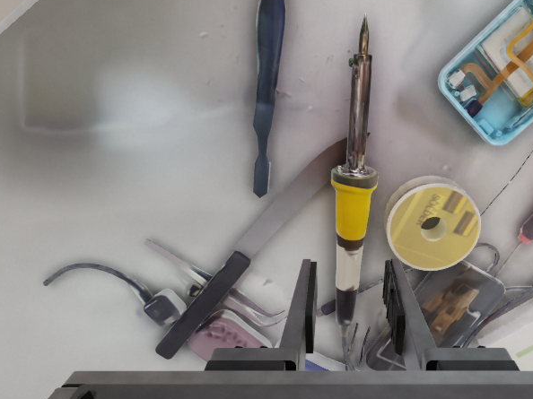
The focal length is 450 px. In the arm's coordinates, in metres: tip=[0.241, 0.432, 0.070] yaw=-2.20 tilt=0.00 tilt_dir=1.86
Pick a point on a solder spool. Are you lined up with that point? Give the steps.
Solder spool: pixel (414, 203)
Where the gripper would land: (346, 219)
Error right in the picture ≈ 0.045 m
Error up in the picture ≈ 0.010 m
Picture right, in the arm's axes = (cos(yaw), sin(yaw)) = (cos(-2.20), sin(-2.20)) = (-0.589, -0.808)
Picture up, in the arm's axes = (-sin(yaw), cos(yaw)) = (0.808, -0.589)
Move = error right · picture right + error up · picture up = 0.045 · (-0.589, -0.808) + 0.010 · (0.808, -0.589) = (-0.018, -0.042) m
Target = tip + move = (0.241, 0.432) + (-0.018, -0.042) = (0.223, 0.390) m
Distance to move = √((-0.018)² + (-0.042)²) = 0.046 m
Lined up (within 0.02 m)? 0.046 ≥ 0.02, so no
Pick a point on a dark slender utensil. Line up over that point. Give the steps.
Dark slender utensil: pixel (268, 52)
Where the gripper would land: (346, 219)
Error right in the picture ≈ -0.048 m
Error up in the picture ≈ 0.105 m
Picture right, in the arm's axes = (cos(yaw), sin(yaw)) = (cos(-2.20), sin(-2.20)) = (-0.589, -0.808)
Picture up, in the arm's axes = (-sin(yaw), cos(yaw)) = (0.808, -0.589)
Move = error right · picture right + error up · picture up = -0.048 · (-0.589, -0.808) + 0.105 · (0.808, -0.589) = (0.113, -0.023) m
Target = tip + move = (0.241, 0.432) + (0.113, -0.023) = (0.354, 0.409) m
Distance to move = √(0.113² + (-0.023)²) = 0.115 m
Lined up before the move (within 0.02 m)? 0.115 ≥ 0.02, so no
